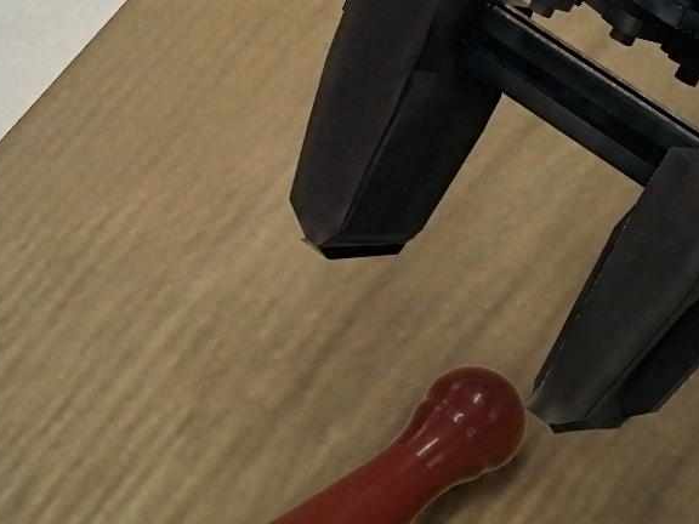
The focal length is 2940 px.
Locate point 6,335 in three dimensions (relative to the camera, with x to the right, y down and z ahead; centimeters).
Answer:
(-6.0, 1.3, 51.4)

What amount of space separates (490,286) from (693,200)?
98mm

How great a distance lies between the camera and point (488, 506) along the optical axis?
485 mm

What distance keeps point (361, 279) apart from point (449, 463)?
5.3 centimetres

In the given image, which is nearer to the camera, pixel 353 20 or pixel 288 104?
pixel 353 20

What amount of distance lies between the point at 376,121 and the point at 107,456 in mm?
84

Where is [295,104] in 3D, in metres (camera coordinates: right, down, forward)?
(-0.010, -0.029, 0.545)

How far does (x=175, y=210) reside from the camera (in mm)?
530

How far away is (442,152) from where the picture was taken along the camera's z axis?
46.5 cm

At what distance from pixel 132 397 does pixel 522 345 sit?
0.068 meters

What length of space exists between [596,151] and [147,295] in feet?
0.358

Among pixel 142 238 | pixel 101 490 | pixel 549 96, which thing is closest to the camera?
pixel 549 96

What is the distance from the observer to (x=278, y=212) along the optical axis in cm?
52.9

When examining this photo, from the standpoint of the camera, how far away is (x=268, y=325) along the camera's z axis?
0.512 metres

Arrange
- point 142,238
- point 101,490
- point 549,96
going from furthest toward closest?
1. point 142,238
2. point 101,490
3. point 549,96

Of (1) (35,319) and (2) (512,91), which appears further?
(1) (35,319)

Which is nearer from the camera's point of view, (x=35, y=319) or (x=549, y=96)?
(x=549, y=96)

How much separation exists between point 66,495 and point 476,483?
69 millimetres

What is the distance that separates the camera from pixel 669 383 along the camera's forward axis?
44.7cm

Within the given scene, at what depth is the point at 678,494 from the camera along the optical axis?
1.591ft

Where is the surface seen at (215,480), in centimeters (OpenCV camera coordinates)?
(-2.2, 3.7, 49.2)

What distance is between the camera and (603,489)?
48.6cm

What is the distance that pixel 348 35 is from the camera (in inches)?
17.84
